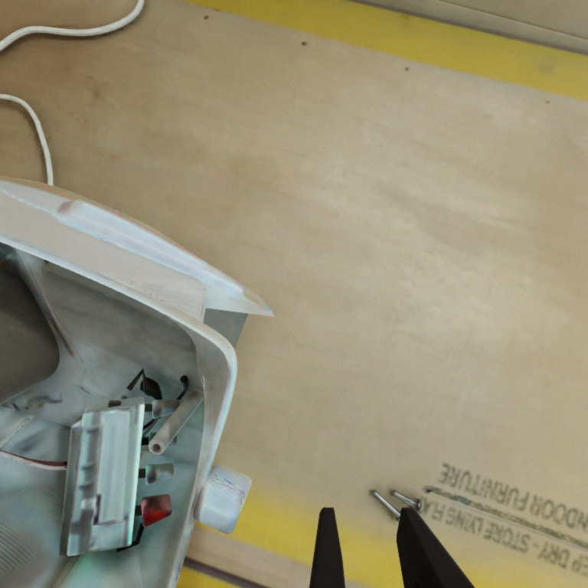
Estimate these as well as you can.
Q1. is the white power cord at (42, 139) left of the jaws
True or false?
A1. true

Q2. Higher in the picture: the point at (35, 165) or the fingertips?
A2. The point at (35, 165) is higher in the picture.

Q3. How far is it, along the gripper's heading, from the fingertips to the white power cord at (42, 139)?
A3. Approximately 23.1 cm.

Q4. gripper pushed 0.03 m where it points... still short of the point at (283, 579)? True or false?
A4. true

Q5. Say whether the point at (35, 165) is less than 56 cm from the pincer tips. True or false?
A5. true

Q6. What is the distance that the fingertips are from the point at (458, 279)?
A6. That's about 20.5 cm.

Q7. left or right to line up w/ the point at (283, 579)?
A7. Left, that's it.

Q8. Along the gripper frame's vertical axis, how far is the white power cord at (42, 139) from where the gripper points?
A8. The gripper should go 9.0 cm up.

